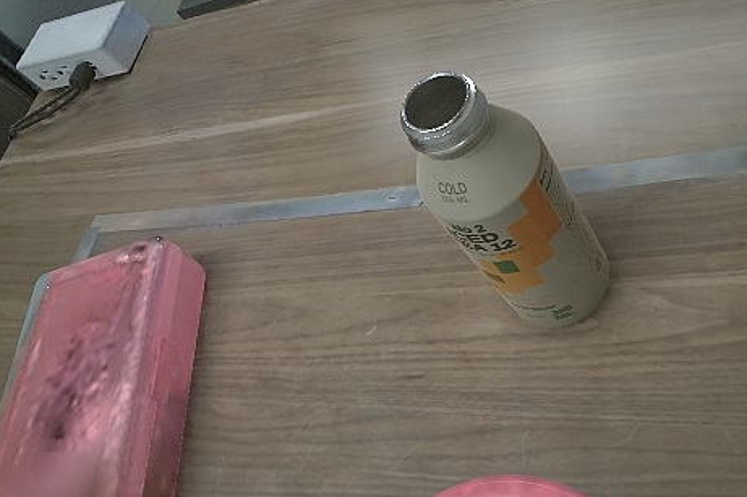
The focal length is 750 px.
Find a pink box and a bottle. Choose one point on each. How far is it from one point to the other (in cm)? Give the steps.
Pink box: pixel (128, 394), depth ~ 48.9 cm
Bottle: pixel (509, 190), depth ~ 34.3 cm
Offset across the image ~ 26.8 cm
Depth offset = 48.9 - 34.3 = 14.6 cm
Distance = sqrt(offset across the image**2 + depth offset**2) = sqrt(26.8**2 + 14.6**2) = 30.5 cm
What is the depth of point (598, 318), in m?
0.439
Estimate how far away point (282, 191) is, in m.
0.617
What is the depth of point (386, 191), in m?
0.567
